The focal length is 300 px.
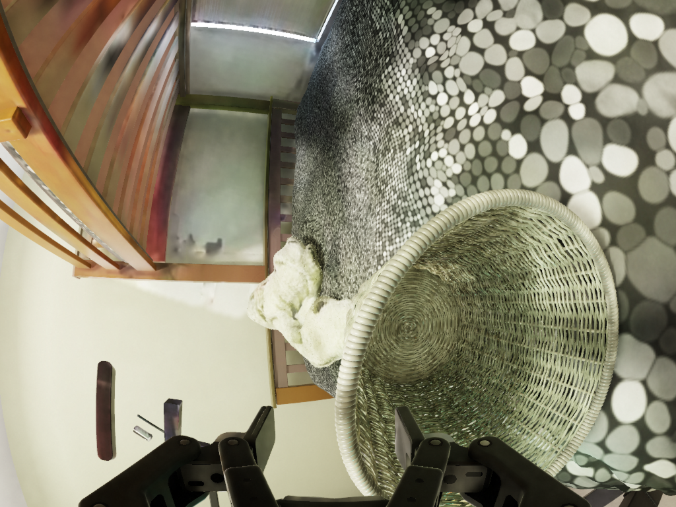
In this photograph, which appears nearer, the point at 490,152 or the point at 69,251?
the point at 490,152

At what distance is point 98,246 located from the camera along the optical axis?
102.2 cm

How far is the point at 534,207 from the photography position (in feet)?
0.61

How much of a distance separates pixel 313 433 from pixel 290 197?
1185mm

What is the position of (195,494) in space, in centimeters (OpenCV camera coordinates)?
(-5.5, 9.3, 7.8)

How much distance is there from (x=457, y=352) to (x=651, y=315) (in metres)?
0.30

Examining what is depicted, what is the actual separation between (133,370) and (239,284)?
0.68m

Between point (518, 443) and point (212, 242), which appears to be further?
point (212, 242)

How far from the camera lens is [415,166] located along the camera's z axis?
1.687ft

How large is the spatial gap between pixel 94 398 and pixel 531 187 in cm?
168.8

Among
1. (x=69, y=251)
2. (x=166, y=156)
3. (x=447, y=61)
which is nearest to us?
(x=447, y=61)

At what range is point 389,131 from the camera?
0.61 m

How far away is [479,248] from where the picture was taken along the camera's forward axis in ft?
1.00

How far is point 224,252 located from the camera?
54.04 inches

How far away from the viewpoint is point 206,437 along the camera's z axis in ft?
3.59

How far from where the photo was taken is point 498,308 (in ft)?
1.16

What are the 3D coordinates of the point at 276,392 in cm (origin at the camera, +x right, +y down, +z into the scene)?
(-26.1, 58.8, 114.2)
